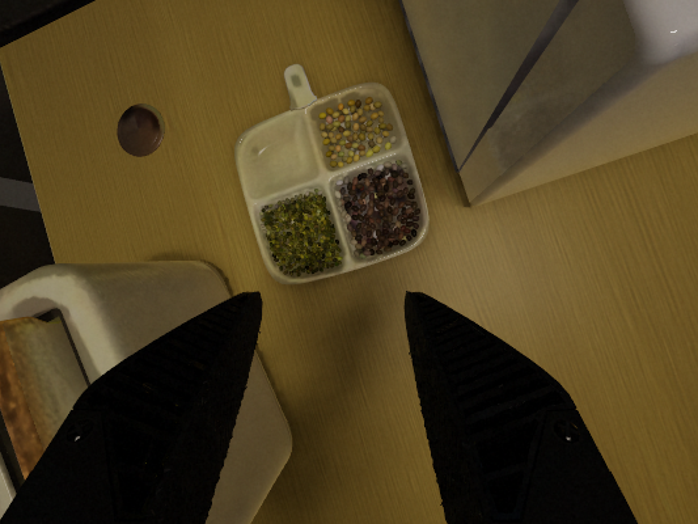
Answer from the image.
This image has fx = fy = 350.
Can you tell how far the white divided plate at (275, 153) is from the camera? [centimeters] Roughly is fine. The white divided plate at (275, 153) sits about 36 centimeters away.
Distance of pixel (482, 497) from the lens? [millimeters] 60 millimeters from the camera.
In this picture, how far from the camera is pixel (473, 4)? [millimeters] 172 millimeters.
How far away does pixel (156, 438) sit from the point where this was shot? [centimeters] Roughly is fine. It's about 7 centimeters away.
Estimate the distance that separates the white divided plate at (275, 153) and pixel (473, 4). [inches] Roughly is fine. The distance is about 9 inches.
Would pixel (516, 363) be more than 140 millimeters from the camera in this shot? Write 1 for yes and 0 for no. 0
